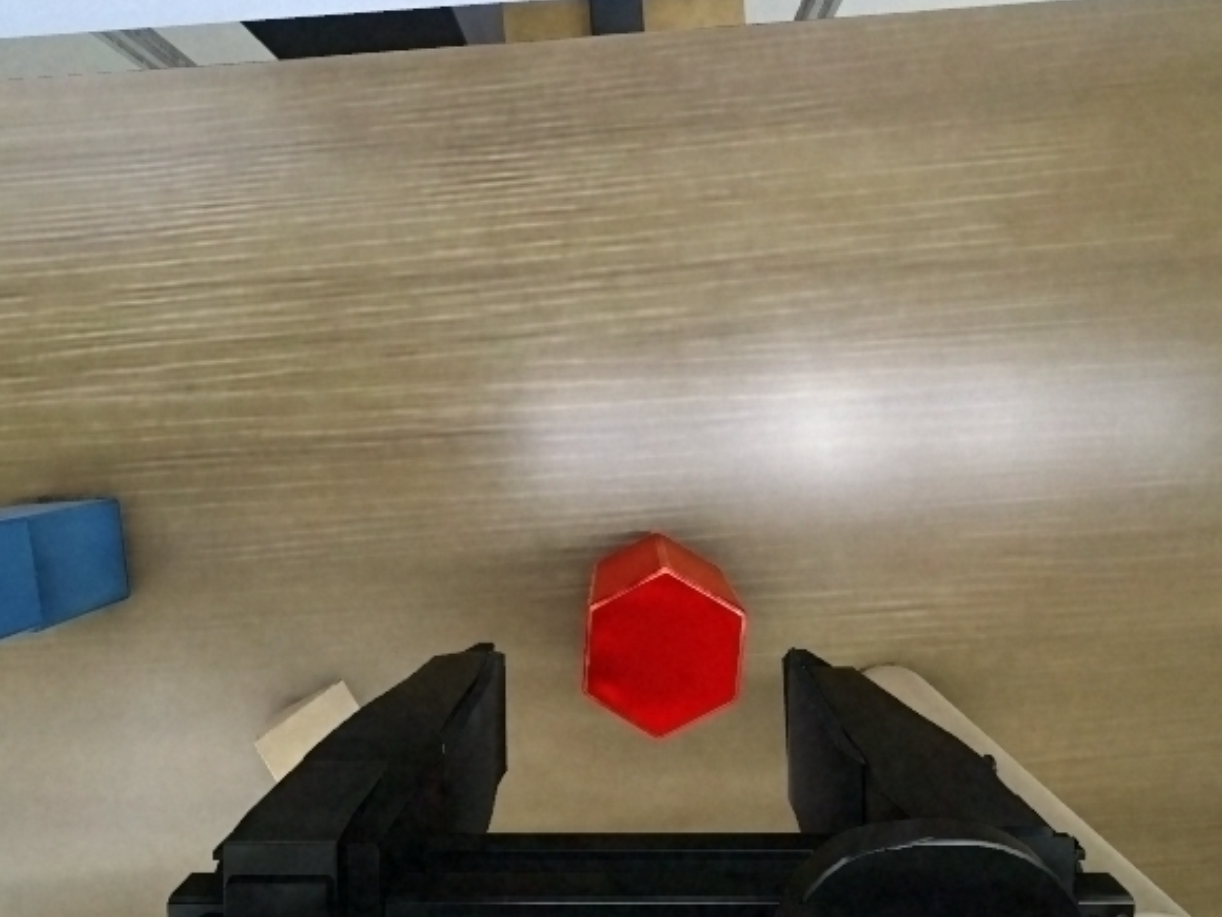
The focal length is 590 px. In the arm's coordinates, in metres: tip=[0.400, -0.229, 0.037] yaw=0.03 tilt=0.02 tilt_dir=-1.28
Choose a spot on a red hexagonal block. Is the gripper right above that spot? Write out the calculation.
Red hexagonal block: pixel (677, 660)
Spot straight below the gripper: (640, 648)
Offset right in the picture ≈ 0.009 m
Offset up in the picture ≈ -0.002 m
Picture right, in the arm's axes = (cos(yaw), sin(yaw)) = (cos(0.03), sin(0.03)) = (1.000, 0.030)
Picture up, in the arm's axes = (-sin(yaw), cos(yaw)) = (-0.030, 1.000)
Move = offset right * picture right + offset up * picture up = 0.009 * (1.000, 0.030) + (-0.002) * (-0.030, 1.000) = (0.009, -0.002) m
New position = tip + move = (0.400, -0.229) + (0.009, -0.002) = (0.409, -0.231) m
Distance to move = sqrt(0.009^2 + (-0.002)^2) = 0.009 m
Lined up (within 0.02 m)? 0.009 < 0.02, so yes
